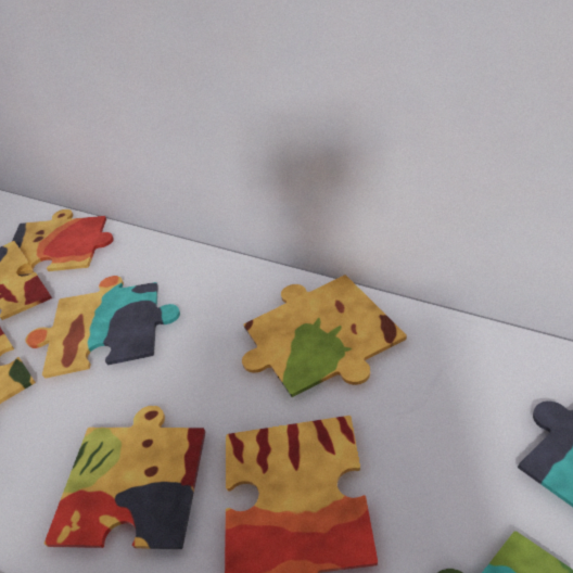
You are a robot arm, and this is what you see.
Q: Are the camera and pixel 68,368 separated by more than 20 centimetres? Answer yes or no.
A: Yes
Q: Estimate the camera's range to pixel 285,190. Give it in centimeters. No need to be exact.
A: Around 27 centimetres
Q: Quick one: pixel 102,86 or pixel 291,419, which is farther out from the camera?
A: Pixel 102,86
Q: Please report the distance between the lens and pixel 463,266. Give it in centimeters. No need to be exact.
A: Around 24 centimetres
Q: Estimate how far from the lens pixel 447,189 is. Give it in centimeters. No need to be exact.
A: Around 22 centimetres
